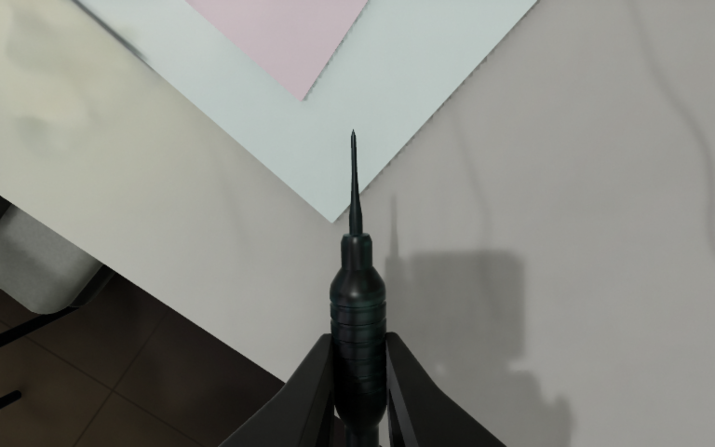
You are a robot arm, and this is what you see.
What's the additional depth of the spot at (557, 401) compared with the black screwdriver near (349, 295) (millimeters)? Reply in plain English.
The extra depth of the spot at (557, 401) over the black screwdriver near (349, 295) is 84 mm.
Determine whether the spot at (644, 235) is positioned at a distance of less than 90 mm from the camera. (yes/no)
No.
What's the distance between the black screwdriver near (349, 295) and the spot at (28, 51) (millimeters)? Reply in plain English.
Taking depth into account, the black screwdriver near (349, 295) and the spot at (28, 51) are 163 mm apart.
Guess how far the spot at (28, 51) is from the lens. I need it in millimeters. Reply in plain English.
The spot at (28, 51) is at a depth of 156 mm.
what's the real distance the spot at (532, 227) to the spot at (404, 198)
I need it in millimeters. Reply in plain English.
The straight-line distance between the spot at (532, 227) and the spot at (404, 198) is 56 mm.
